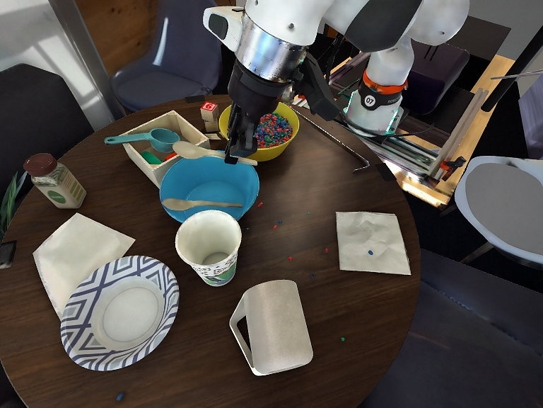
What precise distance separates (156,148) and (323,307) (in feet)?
1.507

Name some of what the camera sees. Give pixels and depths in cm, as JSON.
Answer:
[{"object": "yellow bowl", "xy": [259, 153], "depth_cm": 56.6}, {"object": "paper cup", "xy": [208, 249], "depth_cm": 46.4}, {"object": "white napkin", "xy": [382, 236], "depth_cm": 51.2}, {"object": "wooden spoon", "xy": [198, 152], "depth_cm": 46.4}, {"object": "chair", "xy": [503, 183], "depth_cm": 145.3}, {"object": "white mug", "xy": [268, 336], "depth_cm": 34.0}]

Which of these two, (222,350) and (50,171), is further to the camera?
(50,171)

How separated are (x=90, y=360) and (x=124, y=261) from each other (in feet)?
0.448

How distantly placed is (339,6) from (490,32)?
1.361m

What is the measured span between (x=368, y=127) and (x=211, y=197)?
21.87 inches

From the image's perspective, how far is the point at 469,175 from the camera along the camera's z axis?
58.69 inches

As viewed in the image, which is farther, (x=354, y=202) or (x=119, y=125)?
(x=119, y=125)

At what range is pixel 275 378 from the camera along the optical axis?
0.378 metres

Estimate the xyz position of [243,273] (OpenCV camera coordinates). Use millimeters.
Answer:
(-47, 118, 465)

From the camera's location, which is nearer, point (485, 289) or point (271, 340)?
point (271, 340)

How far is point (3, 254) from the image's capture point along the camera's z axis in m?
0.465

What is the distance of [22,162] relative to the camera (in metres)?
1.291

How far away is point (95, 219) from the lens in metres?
0.514

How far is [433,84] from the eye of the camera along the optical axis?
0.865 metres

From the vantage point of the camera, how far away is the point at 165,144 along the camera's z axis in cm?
57.6

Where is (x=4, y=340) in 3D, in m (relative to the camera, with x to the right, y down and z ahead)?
(-0.382, 0.195, 0.392)

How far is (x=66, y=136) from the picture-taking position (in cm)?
145.2
